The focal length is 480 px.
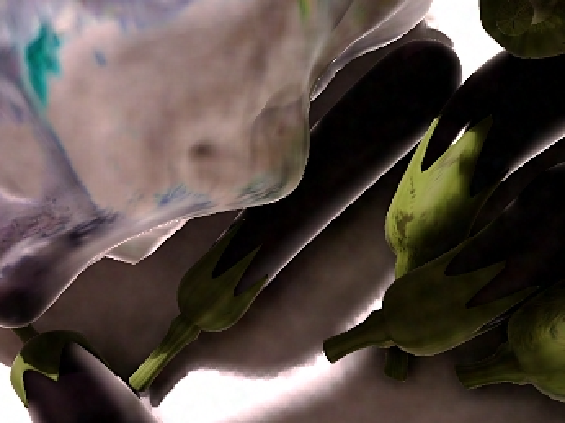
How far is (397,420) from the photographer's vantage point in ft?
0.765

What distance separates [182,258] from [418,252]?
17.7 cm

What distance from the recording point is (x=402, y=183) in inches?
10.10

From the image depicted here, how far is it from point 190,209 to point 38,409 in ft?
0.426

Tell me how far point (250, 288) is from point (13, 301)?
4.56 inches

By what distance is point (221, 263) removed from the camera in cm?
27.9

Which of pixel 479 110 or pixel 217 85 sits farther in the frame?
pixel 479 110

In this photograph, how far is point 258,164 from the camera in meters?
0.232

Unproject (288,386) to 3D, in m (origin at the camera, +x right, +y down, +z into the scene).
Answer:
(0.004, 0.094, 0.265)

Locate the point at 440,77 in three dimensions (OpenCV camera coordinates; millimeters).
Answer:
(97, -82, 285)

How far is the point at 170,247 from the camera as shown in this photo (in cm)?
36.1

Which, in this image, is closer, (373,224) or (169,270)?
(373,224)

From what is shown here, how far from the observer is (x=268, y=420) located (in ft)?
0.851

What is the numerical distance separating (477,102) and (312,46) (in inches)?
3.71

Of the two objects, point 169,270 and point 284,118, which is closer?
point 284,118

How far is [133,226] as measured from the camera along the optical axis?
24.4 centimetres

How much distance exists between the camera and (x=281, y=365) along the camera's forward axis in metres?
0.274
